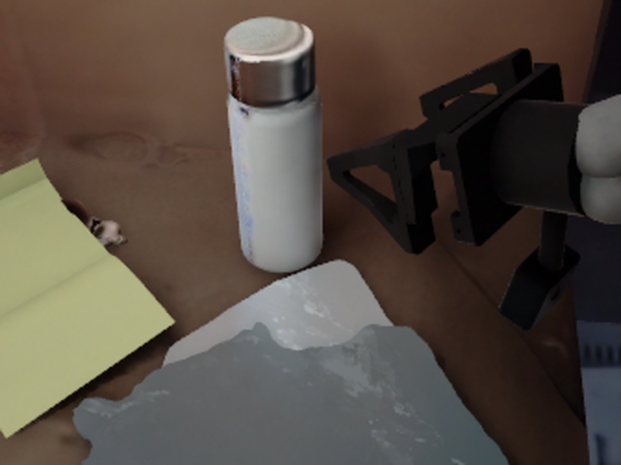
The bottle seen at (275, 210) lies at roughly 596 mm from the camera.
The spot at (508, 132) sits 420 mm from the camera.
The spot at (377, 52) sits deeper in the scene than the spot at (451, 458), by 166 mm.
